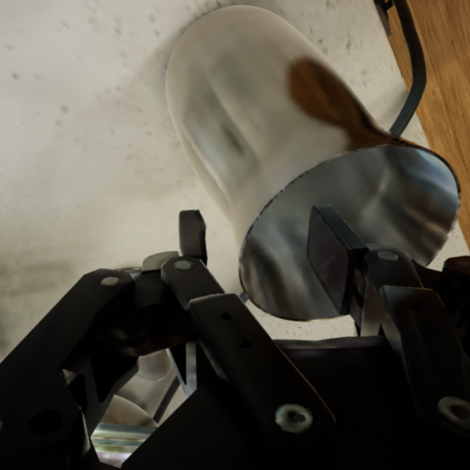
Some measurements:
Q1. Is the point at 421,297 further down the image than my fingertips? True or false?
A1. True.

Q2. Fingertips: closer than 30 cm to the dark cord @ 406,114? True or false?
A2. True.

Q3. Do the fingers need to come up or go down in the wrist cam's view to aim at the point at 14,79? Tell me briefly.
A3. Up in the wrist-cam view.

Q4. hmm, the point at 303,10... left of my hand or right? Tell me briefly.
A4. The answer is right.

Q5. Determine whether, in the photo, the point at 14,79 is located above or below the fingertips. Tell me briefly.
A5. In the photo, the point at 14,79 is above the fingertips.

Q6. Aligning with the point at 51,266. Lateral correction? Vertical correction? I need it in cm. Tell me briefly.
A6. 11.9 cm to the left and 10.6 cm down, roughly.

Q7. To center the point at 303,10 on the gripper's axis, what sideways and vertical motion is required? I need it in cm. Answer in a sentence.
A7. Move the gripper 5.0 cm to the right and 7.1 cm up.

